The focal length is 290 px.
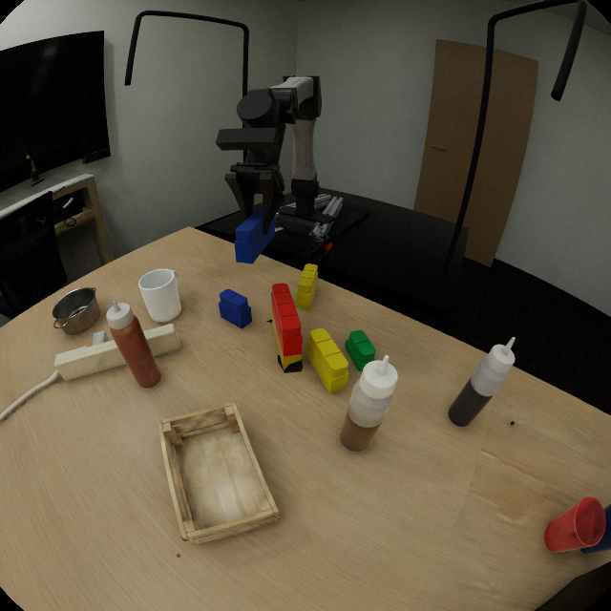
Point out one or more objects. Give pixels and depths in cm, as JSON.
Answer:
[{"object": "brown sauce bottle", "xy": [365, 414], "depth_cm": 30.0}, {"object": "dark sauce bottle", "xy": [474, 390], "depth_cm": 34.4}, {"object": "red building block", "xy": [282, 296], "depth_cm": 48.5}, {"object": "blue building block", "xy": [247, 236], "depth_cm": 44.0}, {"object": "white power strip cord", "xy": [26, 394], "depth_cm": 34.7}, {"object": "small wooden crate", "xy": [221, 493], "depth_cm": 30.1}]

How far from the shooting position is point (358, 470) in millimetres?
341

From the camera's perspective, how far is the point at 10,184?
0.989 meters

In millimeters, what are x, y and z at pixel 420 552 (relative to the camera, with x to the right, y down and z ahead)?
(142, 305, 240)

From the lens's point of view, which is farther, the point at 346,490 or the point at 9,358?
the point at 9,358

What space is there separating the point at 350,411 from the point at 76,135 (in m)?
2.223

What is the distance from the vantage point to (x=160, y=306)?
1.742ft

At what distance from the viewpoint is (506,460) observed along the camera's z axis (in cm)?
32.8

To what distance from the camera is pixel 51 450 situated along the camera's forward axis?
292 mm

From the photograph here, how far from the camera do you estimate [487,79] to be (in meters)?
0.428

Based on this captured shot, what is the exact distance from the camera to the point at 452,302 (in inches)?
26.34

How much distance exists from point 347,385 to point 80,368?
1.610 feet

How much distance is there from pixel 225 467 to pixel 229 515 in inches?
2.69

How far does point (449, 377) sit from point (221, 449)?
0.406 meters

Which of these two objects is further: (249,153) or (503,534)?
(249,153)

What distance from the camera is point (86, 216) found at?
144.6 cm

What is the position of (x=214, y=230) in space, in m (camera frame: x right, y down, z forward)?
(-0.324, -0.266, 0.959)

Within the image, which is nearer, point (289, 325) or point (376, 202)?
point (289, 325)
